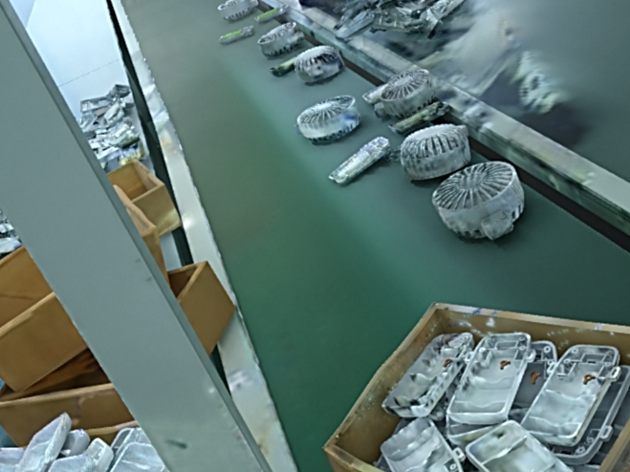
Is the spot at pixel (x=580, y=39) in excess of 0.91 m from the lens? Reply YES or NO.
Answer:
YES.
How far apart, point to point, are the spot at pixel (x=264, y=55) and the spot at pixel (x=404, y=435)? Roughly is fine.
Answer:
1.4 m.
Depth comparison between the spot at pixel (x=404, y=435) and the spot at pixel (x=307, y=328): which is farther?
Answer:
The spot at pixel (x=307, y=328).
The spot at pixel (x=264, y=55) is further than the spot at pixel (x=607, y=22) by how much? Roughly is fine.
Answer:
0.6 m.
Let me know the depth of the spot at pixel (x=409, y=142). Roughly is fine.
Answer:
1.0 m.
